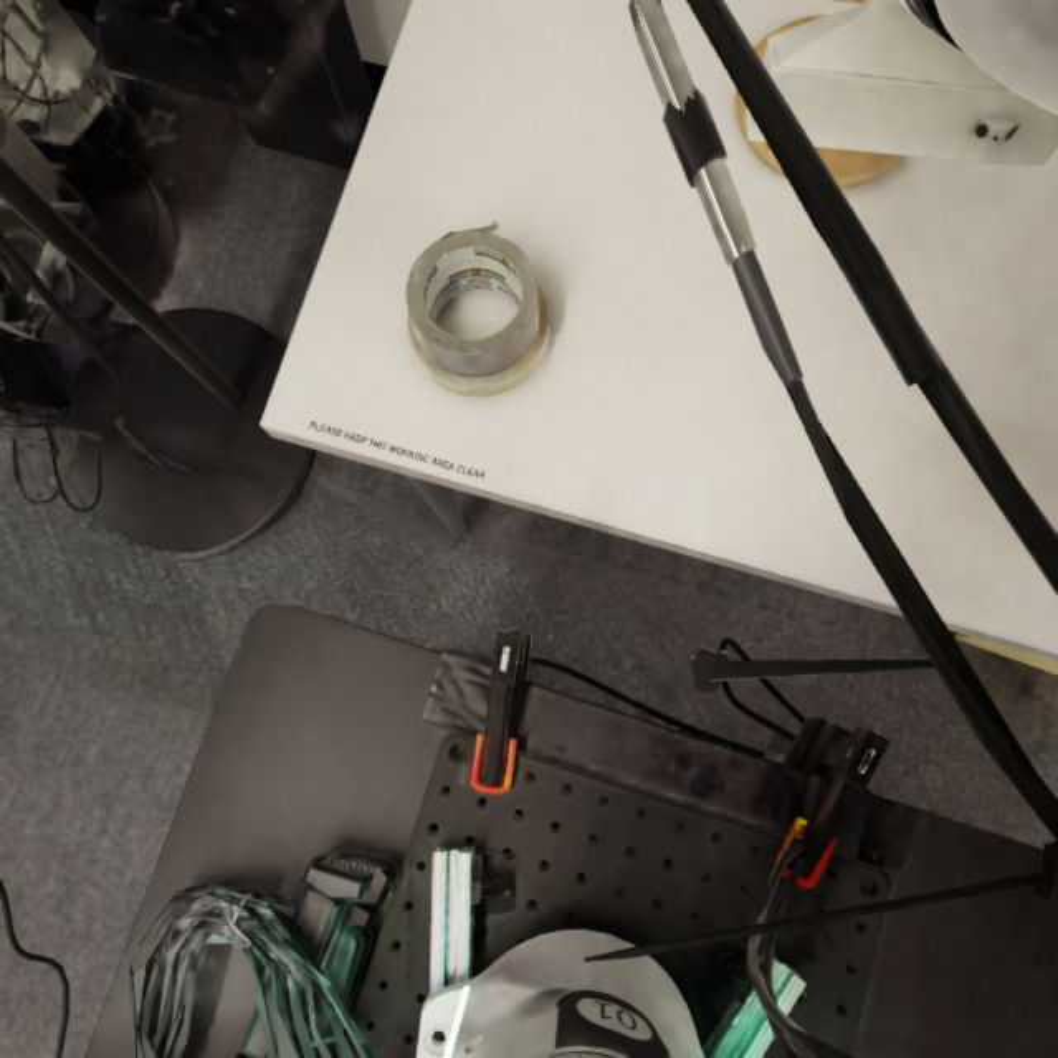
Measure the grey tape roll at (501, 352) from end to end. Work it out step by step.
Physical size ~ 11.3 cm
Edge pixels: (451, 231), (499, 373)
Apparent size = sqrt((499 - 451)**2 + (373 - 231)**2) = 150 px
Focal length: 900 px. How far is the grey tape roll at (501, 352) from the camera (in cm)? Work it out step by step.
Depth = focal length * physical size / apparent size = 900 * 11.3 / 150 = 67.8 cm
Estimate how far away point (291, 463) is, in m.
1.466
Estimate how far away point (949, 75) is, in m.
0.360
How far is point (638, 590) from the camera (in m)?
1.450
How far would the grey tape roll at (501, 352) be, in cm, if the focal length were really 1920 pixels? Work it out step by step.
Depth = focal length * physical size / apparent size = 1920 * 11.3 / 150 = 144.6 cm
